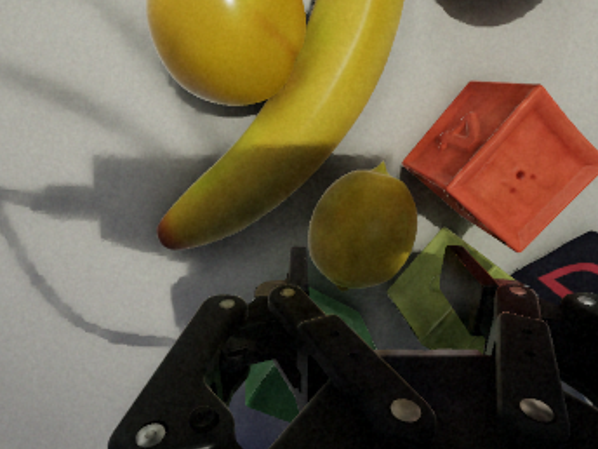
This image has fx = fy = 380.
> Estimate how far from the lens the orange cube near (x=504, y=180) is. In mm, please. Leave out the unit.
167
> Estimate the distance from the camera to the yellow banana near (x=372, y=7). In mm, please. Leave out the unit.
150
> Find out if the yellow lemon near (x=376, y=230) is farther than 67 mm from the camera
Yep.
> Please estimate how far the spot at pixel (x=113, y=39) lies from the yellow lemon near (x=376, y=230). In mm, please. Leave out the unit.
143
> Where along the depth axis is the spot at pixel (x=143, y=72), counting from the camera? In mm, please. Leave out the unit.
180
